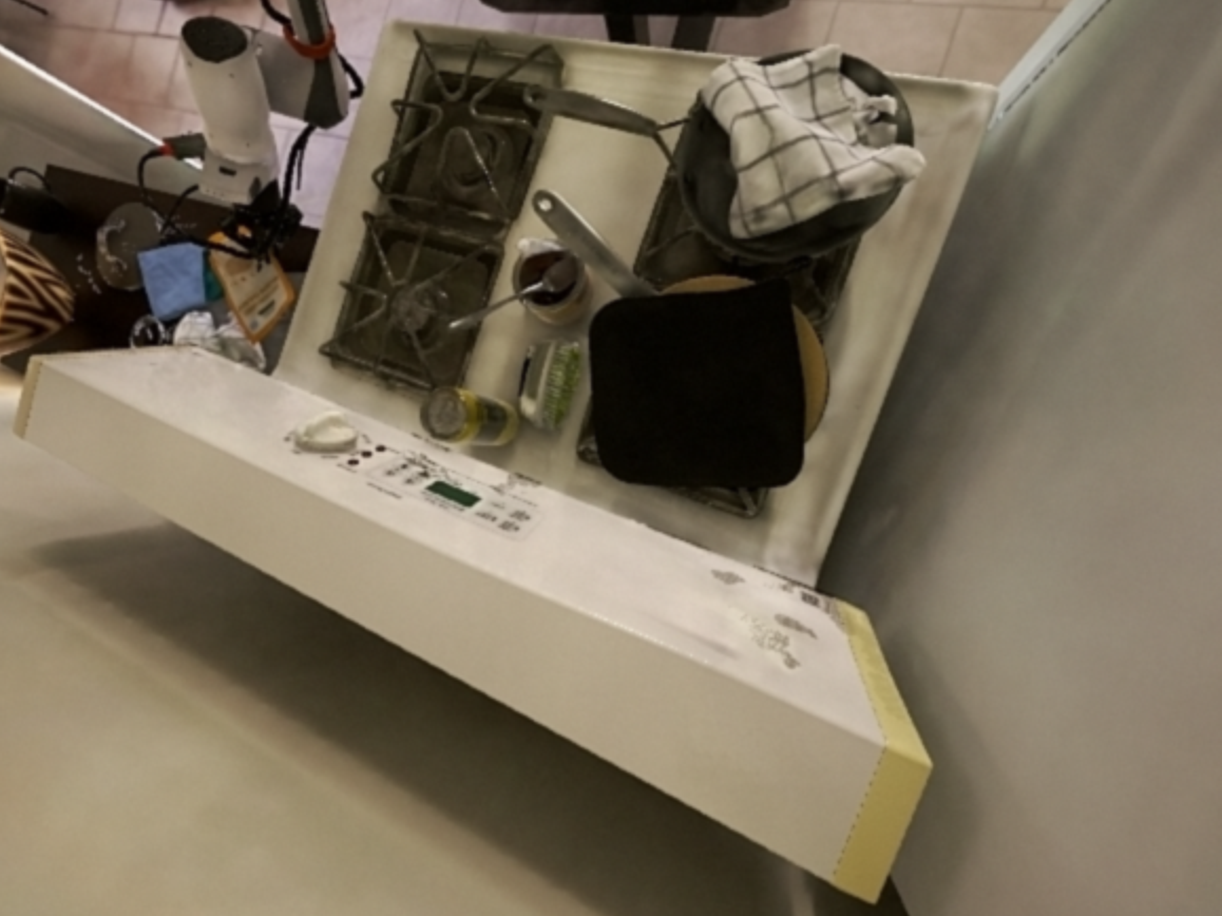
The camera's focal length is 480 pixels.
what depth is the zebra striped bowl at (x=34, y=290) at
Answer in a sentence.
It's about 96.6 cm away.
Range to the black square pot holder at (x=708, y=444)? Tell me briefly.
About 40.8 cm.
what is distance of the blue cloth at (x=167, y=281) to the camera
Answer in a sentence.
I'd estimate 98.6 cm.
How wide must the gripper open to fit around the black square pot holder at (x=708, y=444)? Tell me briefly.
17.6 cm
